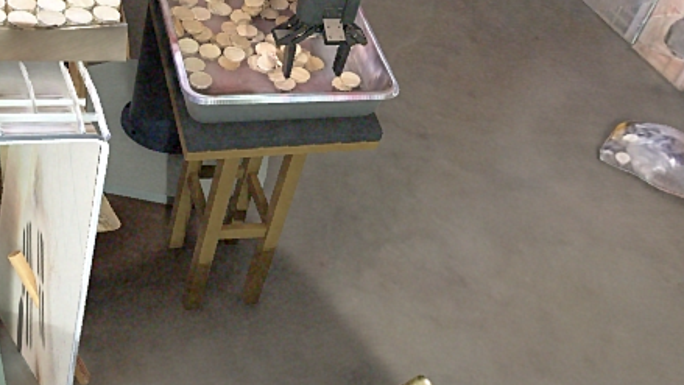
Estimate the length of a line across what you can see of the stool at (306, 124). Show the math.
True span ~ 31.5 cm
Endpoints: (179, 136), (376, 119)
Span in the image = sqrt((376 - 179)**2 + (136 - 119)**2) = 198 px
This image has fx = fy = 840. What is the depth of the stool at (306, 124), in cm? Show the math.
Distance from the camera = focal length * true span / span in the image = 840 * 31.5 / 198 = 133.6 cm
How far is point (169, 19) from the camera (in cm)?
128.8
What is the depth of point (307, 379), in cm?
161.6
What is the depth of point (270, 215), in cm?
157.2
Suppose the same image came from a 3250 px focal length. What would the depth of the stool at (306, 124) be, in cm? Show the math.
Distance from the camera = focal length * true span / span in the image = 3250 * 31.5 / 198 = 517.0 cm
